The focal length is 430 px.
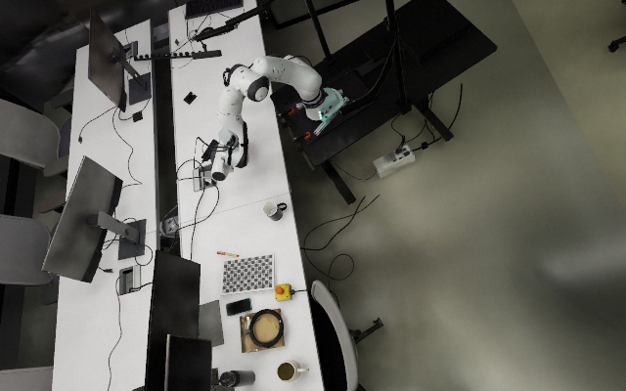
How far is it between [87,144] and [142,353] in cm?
151.7

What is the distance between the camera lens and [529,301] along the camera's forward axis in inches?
99.09

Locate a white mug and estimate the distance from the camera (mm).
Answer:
(291, 370), 1935 mm

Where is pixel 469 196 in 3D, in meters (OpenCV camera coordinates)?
(1.039, 0.010, 2.840)

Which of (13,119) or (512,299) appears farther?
(13,119)

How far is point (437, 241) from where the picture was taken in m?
2.787

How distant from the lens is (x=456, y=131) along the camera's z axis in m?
3.035

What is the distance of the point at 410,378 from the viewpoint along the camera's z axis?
8.323ft

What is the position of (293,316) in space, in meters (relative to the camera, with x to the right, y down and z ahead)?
(-0.095, 0.599, 2.115)

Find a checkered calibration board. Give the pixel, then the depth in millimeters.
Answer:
(252, 273), 2240 millimeters

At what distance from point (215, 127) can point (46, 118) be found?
158.7cm

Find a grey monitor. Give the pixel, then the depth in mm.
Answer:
[87, 206], 2212 mm

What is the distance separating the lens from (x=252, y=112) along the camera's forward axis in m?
2.652

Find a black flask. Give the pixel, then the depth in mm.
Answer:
(241, 379), 1889 mm

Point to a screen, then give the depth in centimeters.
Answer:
(100,59), 256.4 centimeters

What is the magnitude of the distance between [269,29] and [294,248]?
2.451 metres

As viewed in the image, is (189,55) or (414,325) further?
(189,55)

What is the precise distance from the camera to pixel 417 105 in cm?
307.3

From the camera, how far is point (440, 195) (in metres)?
2.894

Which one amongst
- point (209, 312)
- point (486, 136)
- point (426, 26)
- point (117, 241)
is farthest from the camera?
point (486, 136)

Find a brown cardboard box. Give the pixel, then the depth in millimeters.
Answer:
[266, 325], 2094 millimeters

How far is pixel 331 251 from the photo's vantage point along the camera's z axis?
295.8 cm

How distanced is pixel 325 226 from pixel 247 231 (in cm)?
81.5
